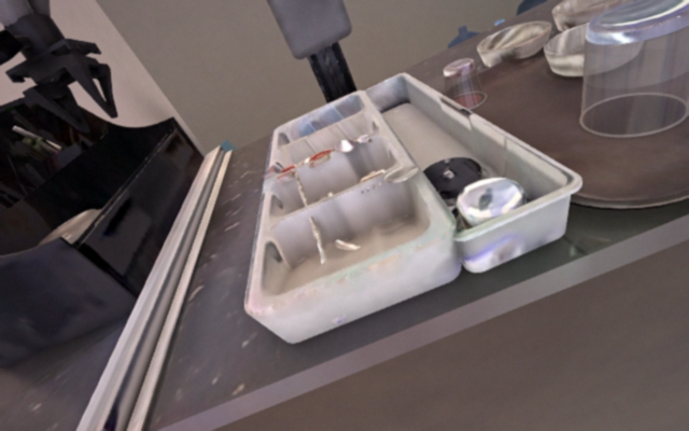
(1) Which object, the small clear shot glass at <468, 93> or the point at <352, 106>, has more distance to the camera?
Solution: The point at <352, 106>.
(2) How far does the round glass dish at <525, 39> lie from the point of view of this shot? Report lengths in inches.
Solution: 21.4 inches.
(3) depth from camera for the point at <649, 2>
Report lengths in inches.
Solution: 10.9 inches.
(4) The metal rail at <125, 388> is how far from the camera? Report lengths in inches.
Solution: 11.3 inches.
